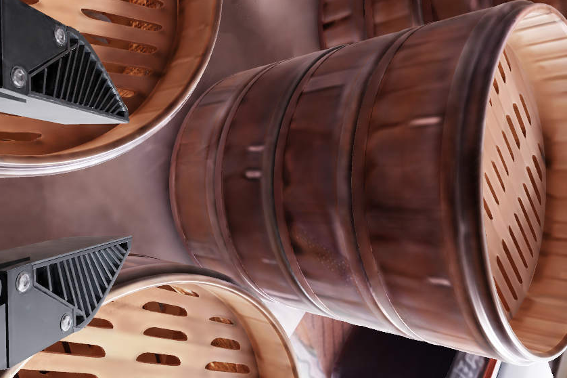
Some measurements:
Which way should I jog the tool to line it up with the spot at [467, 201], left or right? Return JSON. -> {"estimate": "right"}
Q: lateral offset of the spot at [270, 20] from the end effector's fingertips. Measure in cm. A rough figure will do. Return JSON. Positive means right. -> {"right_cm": 2}
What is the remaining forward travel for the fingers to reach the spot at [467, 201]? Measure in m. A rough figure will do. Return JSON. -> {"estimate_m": 0.05}
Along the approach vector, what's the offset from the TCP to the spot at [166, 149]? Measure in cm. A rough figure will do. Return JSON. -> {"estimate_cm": 20}
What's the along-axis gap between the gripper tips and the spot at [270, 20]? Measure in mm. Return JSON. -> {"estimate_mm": 290}
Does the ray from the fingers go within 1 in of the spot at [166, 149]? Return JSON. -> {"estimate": false}
